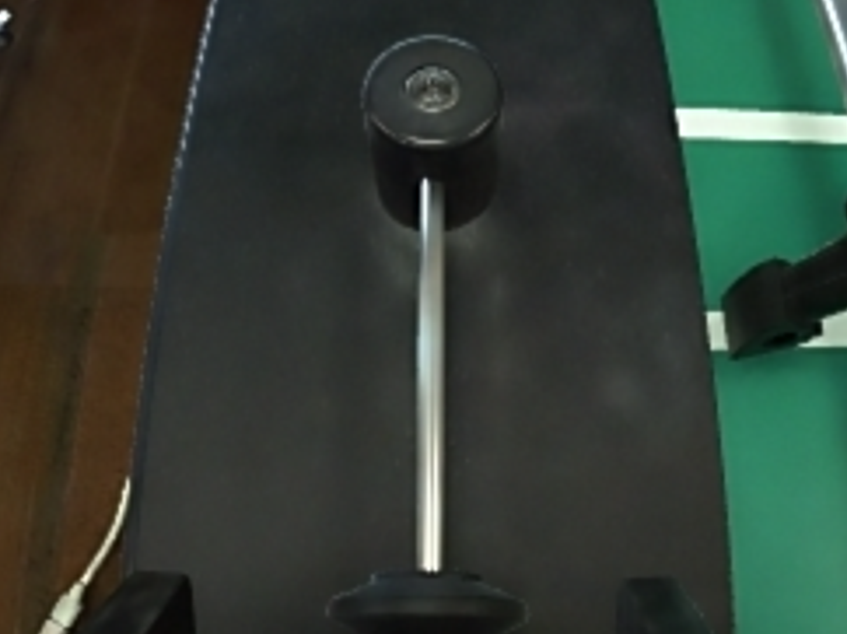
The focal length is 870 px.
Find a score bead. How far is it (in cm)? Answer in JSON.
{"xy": [439, 618], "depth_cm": 11.7}
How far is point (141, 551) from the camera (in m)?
0.15
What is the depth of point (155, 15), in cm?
134.3
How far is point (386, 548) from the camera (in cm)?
15.4
